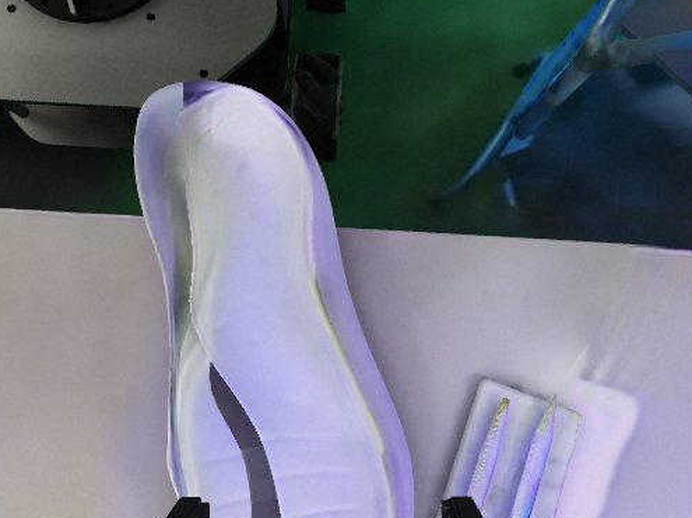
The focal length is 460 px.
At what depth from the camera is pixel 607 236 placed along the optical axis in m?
0.938

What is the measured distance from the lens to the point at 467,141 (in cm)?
96.0

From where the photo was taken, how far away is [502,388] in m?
0.230

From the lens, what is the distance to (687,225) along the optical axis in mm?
946

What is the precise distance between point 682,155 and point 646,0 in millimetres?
516

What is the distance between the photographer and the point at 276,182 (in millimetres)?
204

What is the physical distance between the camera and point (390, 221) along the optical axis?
3.055ft

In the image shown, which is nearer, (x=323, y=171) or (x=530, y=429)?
(x=530, y=429)

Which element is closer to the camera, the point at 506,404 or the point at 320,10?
the point at 506,404

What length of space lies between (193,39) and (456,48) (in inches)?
23.09

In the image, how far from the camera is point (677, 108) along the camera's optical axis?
38.69 inches

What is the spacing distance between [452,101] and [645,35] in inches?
16.80

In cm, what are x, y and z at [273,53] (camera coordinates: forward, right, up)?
(79.7, -12.4, 35.0)

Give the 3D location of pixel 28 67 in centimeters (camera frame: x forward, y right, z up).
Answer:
(61.7, -42.1, 25.4)

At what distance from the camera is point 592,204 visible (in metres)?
0.947

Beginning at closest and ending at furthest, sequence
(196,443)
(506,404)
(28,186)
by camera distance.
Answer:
(196,443) < (506,404) < (28,186)

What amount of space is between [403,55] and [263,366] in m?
0.930

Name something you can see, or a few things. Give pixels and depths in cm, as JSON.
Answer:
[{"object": "white shoe sole", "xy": [266, 314], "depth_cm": 19.6}]
